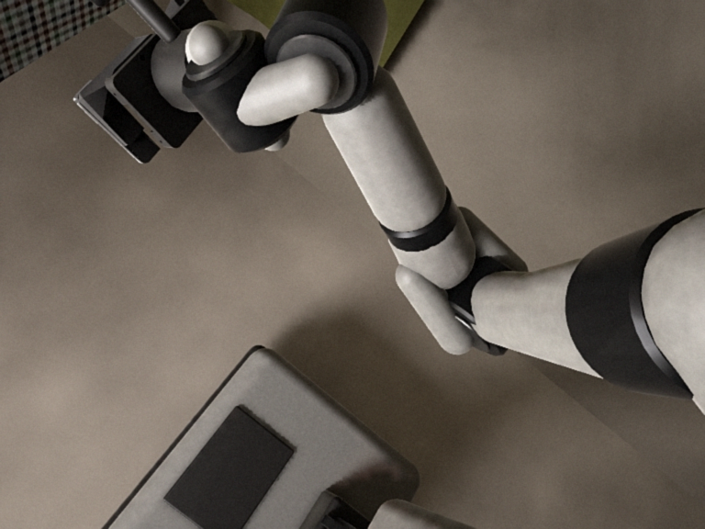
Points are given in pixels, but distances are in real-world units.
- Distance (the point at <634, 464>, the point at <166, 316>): 149.7 centimeters
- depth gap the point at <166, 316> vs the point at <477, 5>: 38.2 centimeters
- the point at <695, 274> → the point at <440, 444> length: 117.7 centimeters
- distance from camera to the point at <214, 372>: 108.0 centimeters
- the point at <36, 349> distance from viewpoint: 96.6 centimeters
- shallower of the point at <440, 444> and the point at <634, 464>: the point at <440, 444>
